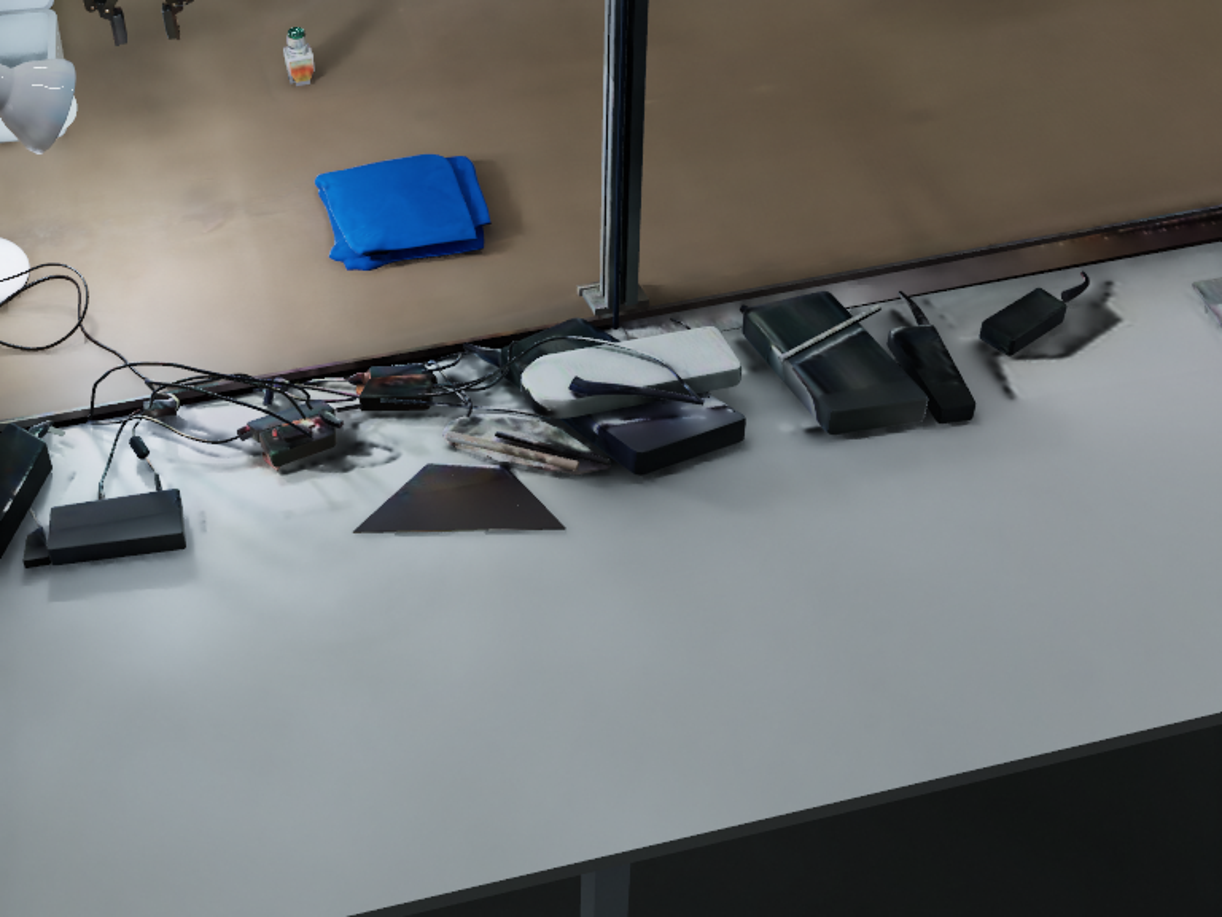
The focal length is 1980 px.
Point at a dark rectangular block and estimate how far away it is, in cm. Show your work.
Pixel: (654, 424)
Edges: (598, 447), (745, 420)
Size in pixels = sqrt((745 - 598)**2 + (447 - 420)**2) = 149 px
Actual size ~ 17.8 cm
Distance from the camera = focal length * actual size / size in pixels = 1980 * 17.8 / 149 = 236.5 cm
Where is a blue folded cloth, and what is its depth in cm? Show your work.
Pixel: (435, 185)
Edges: (331, 224), (483, 195)
Size in pixels = sqrt((483 - 331)**2 + (224 - 195)**2) = 155 px
Actual size ~ 20.4 cm
Distance from the camera = focal length * actual size / size in pixels = 1980 * 20.4 / 155 = 260.6 cm
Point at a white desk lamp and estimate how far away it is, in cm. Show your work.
Pixel: (43, 117)
Edges: (38, 60), (38, 154)
Size in pixels = 154 - 60 = 94 px
Actual size ~ 10.8 cm
Distance from the camera = focal length * actual size / size in pixels = 1980 * 10.8 / 94 = 227.5 cm
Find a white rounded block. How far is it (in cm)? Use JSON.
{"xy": [635, 366], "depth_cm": 235.5}
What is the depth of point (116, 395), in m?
2.389
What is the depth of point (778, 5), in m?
2.977
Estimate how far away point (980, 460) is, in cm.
237.2
